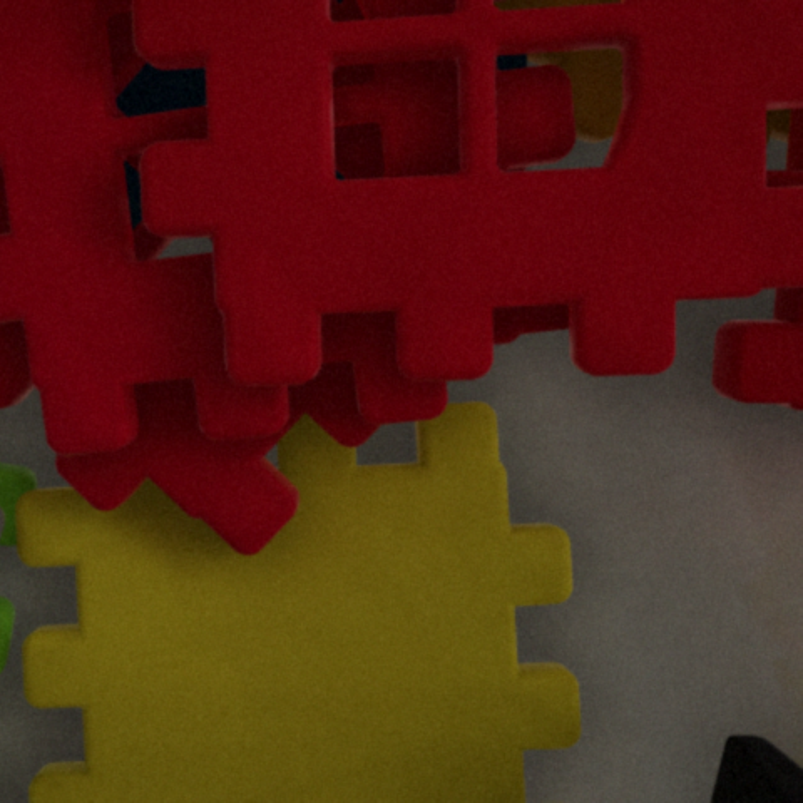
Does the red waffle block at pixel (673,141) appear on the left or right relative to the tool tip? right
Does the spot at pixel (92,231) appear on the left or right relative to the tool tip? left
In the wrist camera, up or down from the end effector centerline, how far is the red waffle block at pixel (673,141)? up 5.7 cm
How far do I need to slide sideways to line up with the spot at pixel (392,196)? right 0.5 cm
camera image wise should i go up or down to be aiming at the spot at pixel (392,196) up
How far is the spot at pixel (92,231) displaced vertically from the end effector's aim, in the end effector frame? up 4.6 cm
